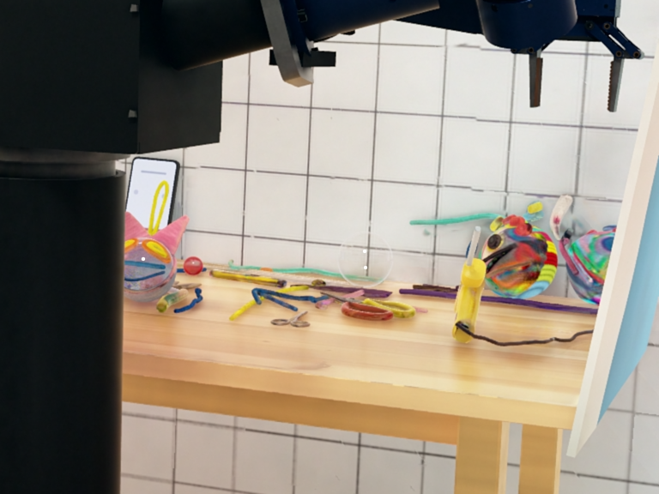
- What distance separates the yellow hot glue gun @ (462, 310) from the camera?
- 1.71 m
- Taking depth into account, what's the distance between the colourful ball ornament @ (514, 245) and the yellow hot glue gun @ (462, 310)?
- 0.27 m
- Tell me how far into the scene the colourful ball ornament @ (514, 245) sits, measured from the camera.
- 1.95 m
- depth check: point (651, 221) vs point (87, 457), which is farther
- point (651, 221)
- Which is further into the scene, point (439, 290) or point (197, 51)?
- point (439, 290)
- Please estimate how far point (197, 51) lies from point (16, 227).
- 0.22 m
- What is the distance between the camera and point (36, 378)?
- 1.28 m
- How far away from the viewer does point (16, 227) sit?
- 1.26 m
